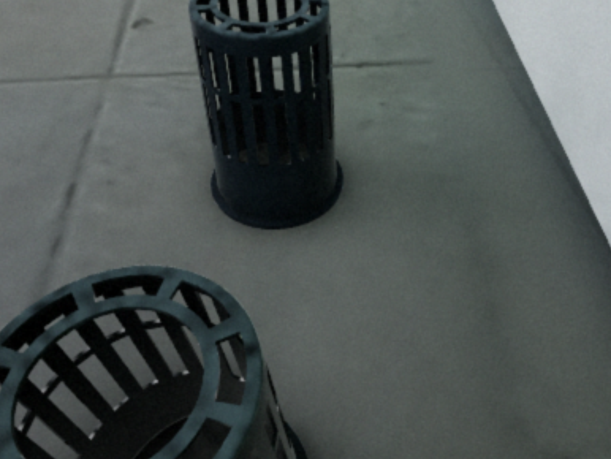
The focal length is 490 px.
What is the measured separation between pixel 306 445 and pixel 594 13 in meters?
0.249

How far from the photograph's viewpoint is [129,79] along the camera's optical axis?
377 millimetres

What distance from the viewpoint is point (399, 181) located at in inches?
11.81

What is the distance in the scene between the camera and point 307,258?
0.265 metres

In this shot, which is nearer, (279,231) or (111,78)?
(279,231)

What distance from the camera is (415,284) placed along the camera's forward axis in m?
0.251

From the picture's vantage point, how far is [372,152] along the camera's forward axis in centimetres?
31.8

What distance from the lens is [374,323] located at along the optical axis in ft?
0.780

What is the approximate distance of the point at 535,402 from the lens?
8.21 inches

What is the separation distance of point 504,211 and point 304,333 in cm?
14.0

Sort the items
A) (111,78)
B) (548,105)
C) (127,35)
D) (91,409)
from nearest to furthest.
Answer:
(91,409), (548,105), (111,78), (127,35)

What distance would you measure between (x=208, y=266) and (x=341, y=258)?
0.069m

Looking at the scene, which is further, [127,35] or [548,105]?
[127,35]

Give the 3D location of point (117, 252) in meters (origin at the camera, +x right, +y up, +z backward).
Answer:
(-0.096, -0.011, -0.273)

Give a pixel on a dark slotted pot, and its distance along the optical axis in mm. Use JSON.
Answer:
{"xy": [247, 122], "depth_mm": 232}

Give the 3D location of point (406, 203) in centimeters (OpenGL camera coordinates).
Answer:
(6.2, 1.6, -28.8)

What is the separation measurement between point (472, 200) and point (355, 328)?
0.113m

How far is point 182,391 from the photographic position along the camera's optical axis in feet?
0.636
